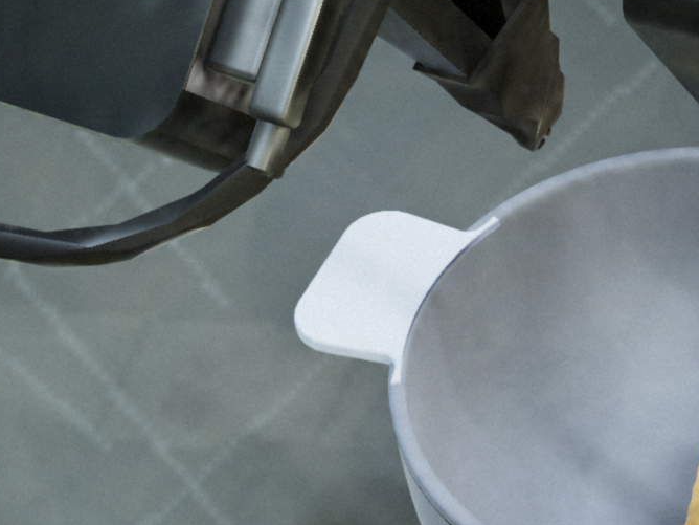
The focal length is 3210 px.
How far is point <465, 38> from me, looking through this camera?
Answer: It's about 582 mm away.
Calculate the distance from point <321, 47> to point <465, 38>.
Answer: They're about 143 mm apart.
How far back from the lens is point <26, 250>?
Answer: 451 mm from the camera.
Please report the distance between the lens and point <321, 47>.
Answer: About 442 mm.
